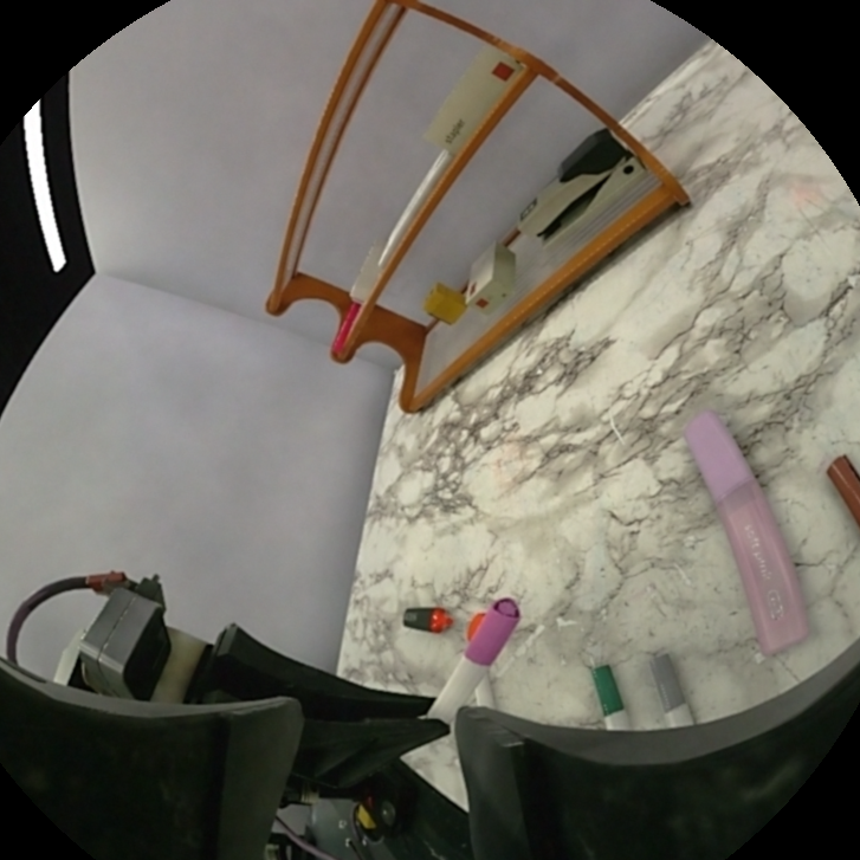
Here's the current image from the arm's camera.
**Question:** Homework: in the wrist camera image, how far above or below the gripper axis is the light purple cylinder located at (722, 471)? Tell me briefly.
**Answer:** I'd say 46mm up.

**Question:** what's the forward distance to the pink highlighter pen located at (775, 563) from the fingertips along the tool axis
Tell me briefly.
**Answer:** Still 13mm.

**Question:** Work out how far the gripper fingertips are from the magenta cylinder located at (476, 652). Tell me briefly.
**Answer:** About 63mm straight-line.

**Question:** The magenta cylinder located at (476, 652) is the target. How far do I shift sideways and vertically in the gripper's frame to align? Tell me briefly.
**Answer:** Go 35mm right and 24mm down.

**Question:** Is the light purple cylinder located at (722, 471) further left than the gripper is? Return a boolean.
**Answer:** false

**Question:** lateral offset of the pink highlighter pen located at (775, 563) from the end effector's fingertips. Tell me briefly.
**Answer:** Maybe 159mm right.

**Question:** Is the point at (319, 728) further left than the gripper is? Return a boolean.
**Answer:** true

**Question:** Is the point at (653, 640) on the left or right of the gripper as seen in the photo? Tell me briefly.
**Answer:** right

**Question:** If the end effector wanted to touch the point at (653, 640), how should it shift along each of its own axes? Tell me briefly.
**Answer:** It's 138mm right, 47mm down and 58mm forward in the gripper's frame.

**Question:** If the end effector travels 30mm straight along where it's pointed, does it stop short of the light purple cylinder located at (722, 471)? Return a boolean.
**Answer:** true

